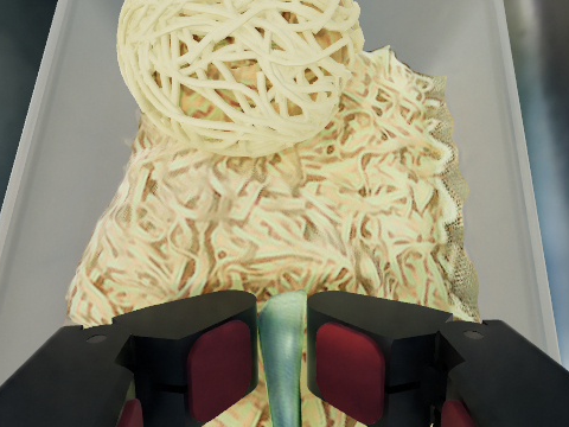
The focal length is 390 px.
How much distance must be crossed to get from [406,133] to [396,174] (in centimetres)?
3.6

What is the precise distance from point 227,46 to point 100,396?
0.17 metres

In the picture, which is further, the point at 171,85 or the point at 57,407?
the point at 171,85

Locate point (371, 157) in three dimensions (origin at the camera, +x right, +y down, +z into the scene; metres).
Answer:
(0.057, -0.037, 0.253)

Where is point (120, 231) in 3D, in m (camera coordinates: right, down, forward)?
(-0.087, 0.010, 0.205)

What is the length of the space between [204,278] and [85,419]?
99mm

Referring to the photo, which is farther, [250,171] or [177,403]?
[250,171]

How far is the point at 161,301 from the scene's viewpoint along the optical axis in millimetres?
195

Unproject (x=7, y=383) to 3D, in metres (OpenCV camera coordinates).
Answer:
(-0.076, 0.047, 0.105)

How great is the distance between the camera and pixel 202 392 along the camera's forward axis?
0.14 metres

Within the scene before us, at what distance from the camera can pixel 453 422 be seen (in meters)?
0.10

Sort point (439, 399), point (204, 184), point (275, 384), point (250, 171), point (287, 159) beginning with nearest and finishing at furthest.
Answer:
1. point (439, 399)
2. point (275, 384)
3. point (204, 184)
4. point (250, 171)
5. point (287, 159)

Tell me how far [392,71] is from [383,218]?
0.13 metres

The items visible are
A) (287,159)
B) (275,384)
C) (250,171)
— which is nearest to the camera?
(275,384)

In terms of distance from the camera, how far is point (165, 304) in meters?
0.16

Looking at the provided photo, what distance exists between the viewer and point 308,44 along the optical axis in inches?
7.98

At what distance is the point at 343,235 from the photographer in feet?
0.72

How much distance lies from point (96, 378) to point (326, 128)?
197mm

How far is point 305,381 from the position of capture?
17.5 centimetres

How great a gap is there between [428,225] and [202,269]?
0.15 meters

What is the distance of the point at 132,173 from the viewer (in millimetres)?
222

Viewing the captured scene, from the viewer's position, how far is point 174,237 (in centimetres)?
18.9
